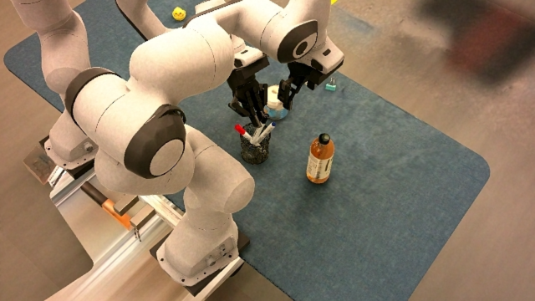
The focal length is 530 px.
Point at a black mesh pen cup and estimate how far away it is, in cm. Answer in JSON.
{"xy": [254, 157], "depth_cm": 154.8}
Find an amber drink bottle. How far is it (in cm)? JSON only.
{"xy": [322, 155], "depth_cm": 142.6}
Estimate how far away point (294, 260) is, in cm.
140.8
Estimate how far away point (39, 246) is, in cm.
221.0
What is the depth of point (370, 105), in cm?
172.3
